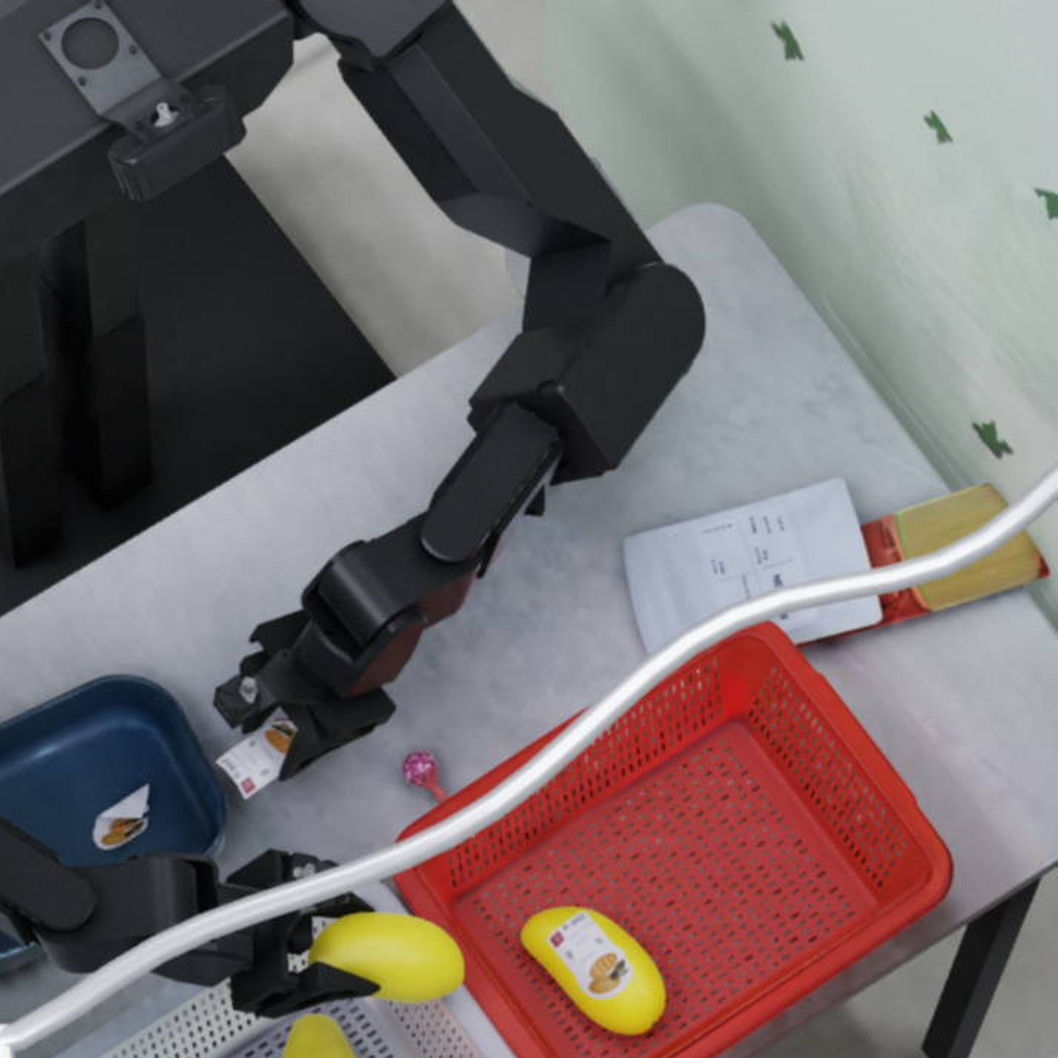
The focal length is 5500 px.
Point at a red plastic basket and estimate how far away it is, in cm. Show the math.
Position in the image: (438, 903)
Opposite edges: (486, 1016), (873, 740)
Size in pixels = sqrt((873 - 486)^2 + (1016 - 740)^2) = 475 px
Real size: about 35.6 cm
Depth = focal length * real size / size in pixels = 5500 * 35.6 / 475 = 412.2 cm
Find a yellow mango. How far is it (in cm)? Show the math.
Position in the image: (415, 967)
Opposite edges: (317, 937), (464, 974)
Size in pixels = sqrt((464 - 317)^2 + (974 - 937)^2) = 152 px
Real size: about 11.2 cm
Depth = focal length * real size / size in pixels = 5500 * 11.2 / 152 = 405.3 cm
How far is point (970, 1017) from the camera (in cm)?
469.9
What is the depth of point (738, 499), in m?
4.228
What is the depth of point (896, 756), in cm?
415.6
